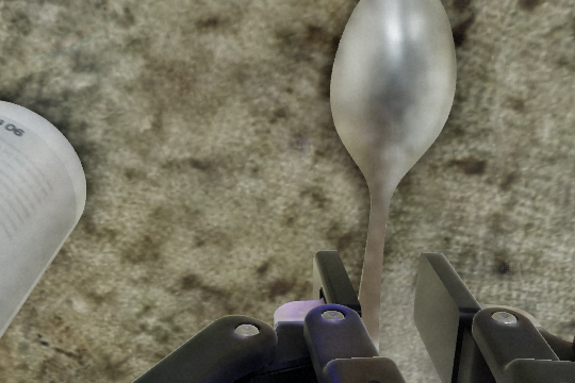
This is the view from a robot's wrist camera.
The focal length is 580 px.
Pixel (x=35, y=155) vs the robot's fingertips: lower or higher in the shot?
higher

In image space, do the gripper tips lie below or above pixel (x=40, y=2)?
below

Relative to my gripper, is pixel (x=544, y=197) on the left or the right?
right

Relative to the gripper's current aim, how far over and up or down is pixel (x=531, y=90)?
43 mm right / 54 mm up

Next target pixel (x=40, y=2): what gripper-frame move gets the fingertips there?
92 mm left / 77 mm up / 11 mm forward

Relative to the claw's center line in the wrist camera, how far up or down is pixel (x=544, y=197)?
21 mm up

